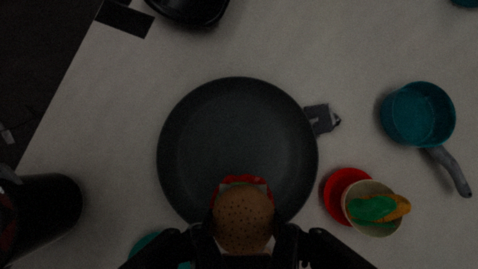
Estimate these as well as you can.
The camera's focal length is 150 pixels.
- how far sideways is the toy corn at pixel [363, 208] from the tool tip
[millimeters]
= 176 right
- Quick one: lateral offset from the jaws to the small blue pan at pixel [426, 103] (millimeters)?
= 347 right
- How deep is the small blue pan at pixel [426, 103] relative to the fingertips, in the gripper's pointing direction (millimeters)?
= 99
- Point the gripper at the small blue pan at pixel [426, 103]: going by the camera picture, up or down?
= up
- i need the depth for the toy corn at pixel [363, 208]
[millimeters]
= 216
